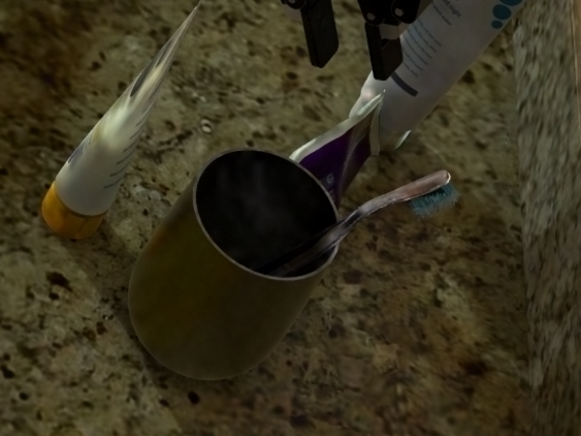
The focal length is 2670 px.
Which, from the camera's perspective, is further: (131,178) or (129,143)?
(131,178)

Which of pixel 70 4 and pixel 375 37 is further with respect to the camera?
pixel 70 4

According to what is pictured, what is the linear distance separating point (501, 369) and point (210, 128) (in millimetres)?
208

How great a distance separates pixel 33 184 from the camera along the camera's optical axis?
1.412 metres

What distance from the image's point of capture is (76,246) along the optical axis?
1400 mm

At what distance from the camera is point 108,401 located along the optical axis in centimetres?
135.2

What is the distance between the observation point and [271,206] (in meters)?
1.370

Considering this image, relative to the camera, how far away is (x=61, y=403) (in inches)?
52.77

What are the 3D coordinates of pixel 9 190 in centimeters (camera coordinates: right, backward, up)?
(-14.7, -140.4, 1.4)

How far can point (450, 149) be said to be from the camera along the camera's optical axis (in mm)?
1546

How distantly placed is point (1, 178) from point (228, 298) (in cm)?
16.8

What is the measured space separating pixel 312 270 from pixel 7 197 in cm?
17.0

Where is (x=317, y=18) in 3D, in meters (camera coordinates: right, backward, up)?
(0.014, -1.419, 0.106)

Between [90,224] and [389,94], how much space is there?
0.199m

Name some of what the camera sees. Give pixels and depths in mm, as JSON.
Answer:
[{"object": "metal cup", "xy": [235, 232], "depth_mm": 1394}, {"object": "toothbrush", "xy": [428, 190], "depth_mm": 1280}, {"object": "white tube", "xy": [83, 172], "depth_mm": 1356}]

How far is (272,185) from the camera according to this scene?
4.457 ft

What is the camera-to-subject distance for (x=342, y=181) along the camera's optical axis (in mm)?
1471

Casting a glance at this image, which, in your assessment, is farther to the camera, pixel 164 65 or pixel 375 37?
pixel 375 37
